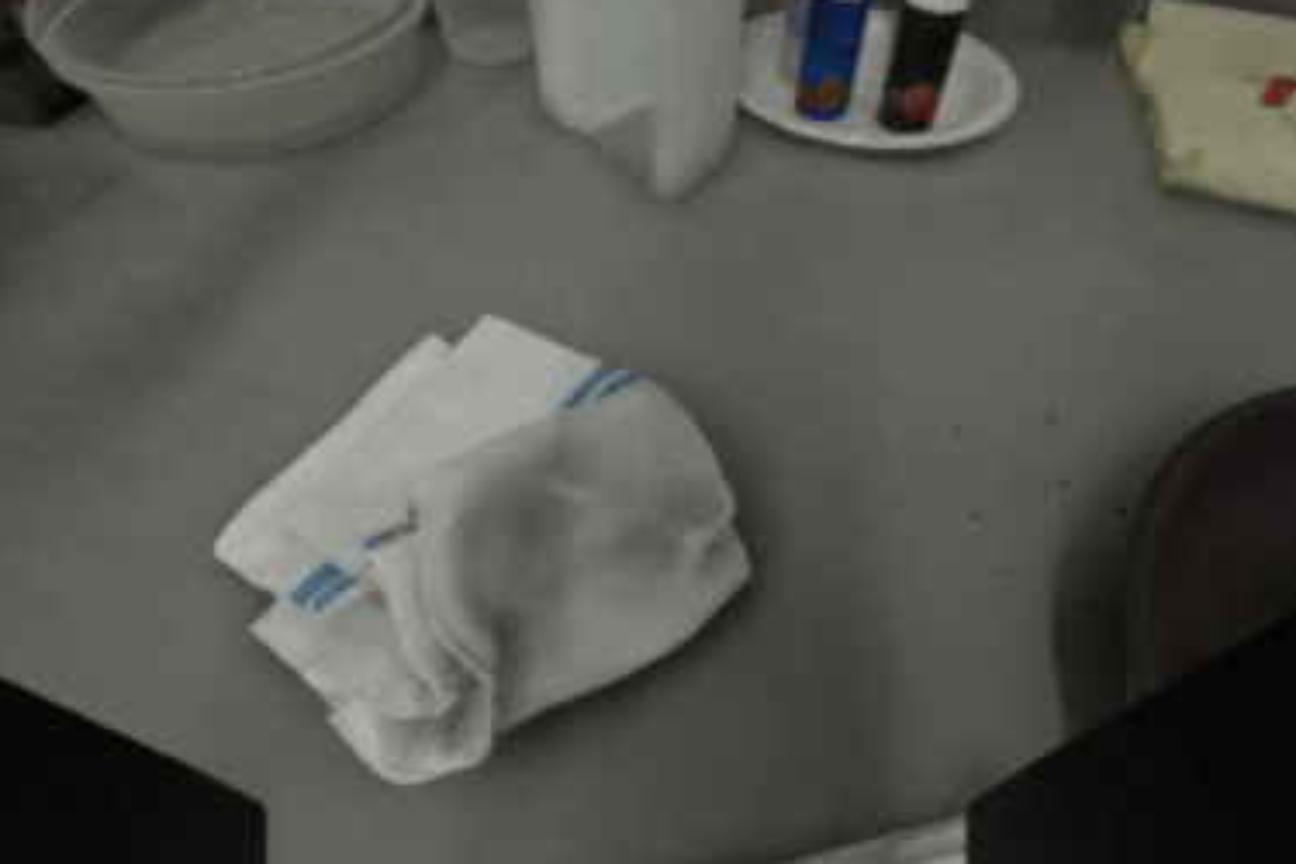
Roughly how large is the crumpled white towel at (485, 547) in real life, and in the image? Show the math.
Physical span: about 16.2 cm
Opposite edges: (317, 690), (668, 394)
Apparent span = sqrt((668 - 317)^2 + (690 - 394)^2) = 459 px
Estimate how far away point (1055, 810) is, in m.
0.062
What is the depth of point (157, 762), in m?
0.062
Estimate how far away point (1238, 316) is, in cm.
41.6
